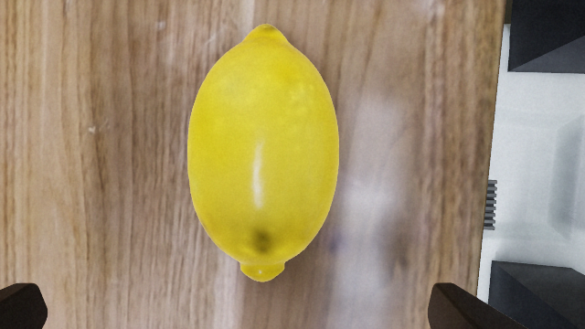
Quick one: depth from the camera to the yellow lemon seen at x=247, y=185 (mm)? 116
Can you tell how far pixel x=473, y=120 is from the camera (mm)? 160
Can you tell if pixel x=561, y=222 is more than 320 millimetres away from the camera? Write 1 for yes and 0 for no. 1
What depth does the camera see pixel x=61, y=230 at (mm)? 192
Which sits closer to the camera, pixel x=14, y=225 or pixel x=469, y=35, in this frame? pixel x=469, y=35
